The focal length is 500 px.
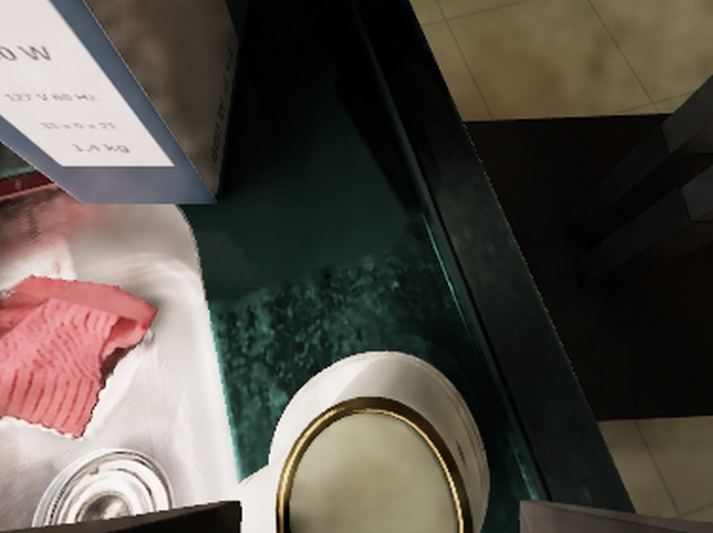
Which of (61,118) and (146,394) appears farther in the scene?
(146,394)

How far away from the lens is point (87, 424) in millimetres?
425

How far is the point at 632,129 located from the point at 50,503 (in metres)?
1.144

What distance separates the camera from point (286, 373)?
0.289 meters

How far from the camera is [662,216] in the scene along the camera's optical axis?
2.206 ft

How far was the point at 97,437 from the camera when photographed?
0.432 meters

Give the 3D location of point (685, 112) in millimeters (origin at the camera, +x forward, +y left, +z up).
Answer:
(601, -413, 200)

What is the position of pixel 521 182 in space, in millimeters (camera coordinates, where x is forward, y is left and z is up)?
(1014, -340, 186)

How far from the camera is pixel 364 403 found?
97 mm

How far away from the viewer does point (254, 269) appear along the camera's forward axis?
304 millimetres

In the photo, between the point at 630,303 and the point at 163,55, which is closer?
the point at 163,55

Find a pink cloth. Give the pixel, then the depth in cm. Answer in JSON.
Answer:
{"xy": [69, 341], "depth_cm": 42.1}

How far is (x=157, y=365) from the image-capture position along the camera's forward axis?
443 millimetres

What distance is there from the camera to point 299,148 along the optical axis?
32.4 cm

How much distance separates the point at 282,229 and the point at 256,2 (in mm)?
186

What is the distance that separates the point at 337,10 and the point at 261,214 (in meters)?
0.171

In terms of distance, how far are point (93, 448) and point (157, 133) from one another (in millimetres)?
308
